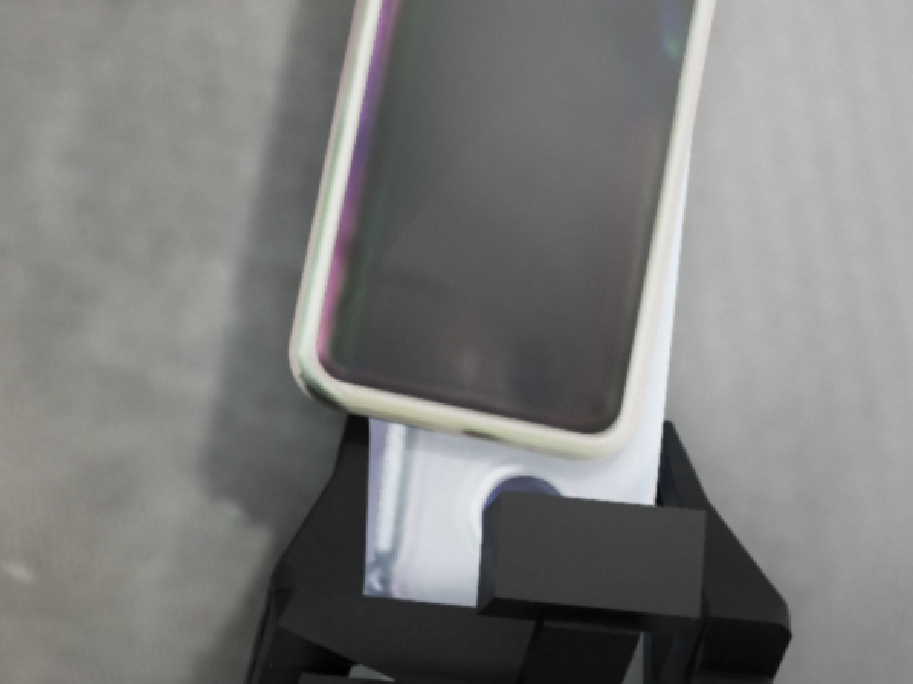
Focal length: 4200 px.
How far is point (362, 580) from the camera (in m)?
0.915
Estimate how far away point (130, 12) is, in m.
1.006
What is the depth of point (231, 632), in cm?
98.5
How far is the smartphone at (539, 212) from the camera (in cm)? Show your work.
Actual size ≈ 8.2 cm
Endpoints: (322, 174), (673, 236)
Size in the image = sqrt((673 - 322)^2 + (236 - 174)^2) = 356 px
Depth = focal length * actual size / size in the image = 4200 * 8.2 / 356 = 96.7 cm
